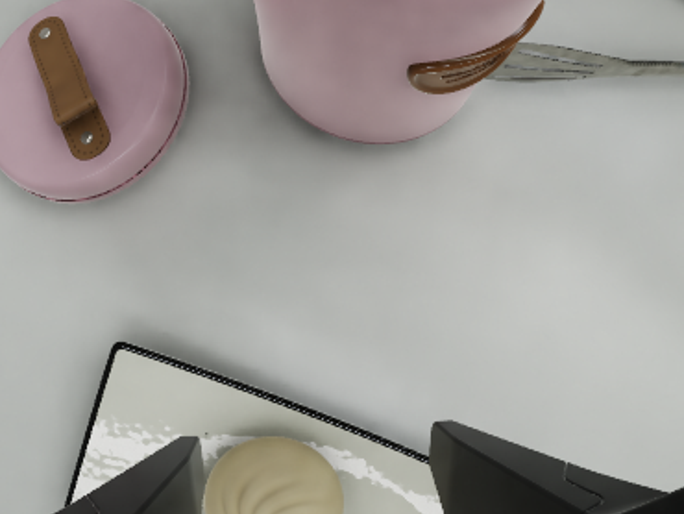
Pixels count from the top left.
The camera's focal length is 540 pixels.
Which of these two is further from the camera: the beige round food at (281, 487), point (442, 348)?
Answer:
Between the beige round food at (281, 487) and point (442, 348), the greater distance from the camera belongs to point (442, 348).
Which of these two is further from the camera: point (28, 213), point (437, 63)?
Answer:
Between point (28, 213) and point (437, 63), the greater distance from the camera belongs to point (28, 213).
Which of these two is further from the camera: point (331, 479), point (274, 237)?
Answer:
Between point (331, 479) and point (274, 237), the greater distance from the camera belongs to point (274, 237).
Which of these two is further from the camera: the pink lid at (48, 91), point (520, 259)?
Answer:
Between the pink lid at (48, 91) and point (520, 259), the greater distance from the camera belongs to point (520, 259).
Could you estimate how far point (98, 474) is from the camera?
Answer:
Point (98, 474) is at a depth of 21.8 cm.
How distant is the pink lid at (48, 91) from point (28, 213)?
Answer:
The 3D distance between point (28, 213) and the pink lid at (48, 91) comes to 6.6 cm.
